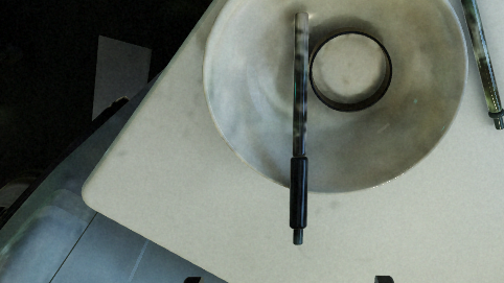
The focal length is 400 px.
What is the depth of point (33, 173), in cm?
132.3
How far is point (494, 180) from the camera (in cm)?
30.1
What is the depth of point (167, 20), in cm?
117.6
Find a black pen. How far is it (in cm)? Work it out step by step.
Position in the image: (299, 46)
Endpoints: (298, 245), (300, 11)
Size in the image = sqrt((300 - 298)**2 + (245 - 11)**2) = 234 px
True size ~ 13.4 cm
Depth = focal length * true size / size in the image = 400 * 13.4 / 234 = 22.9 cm
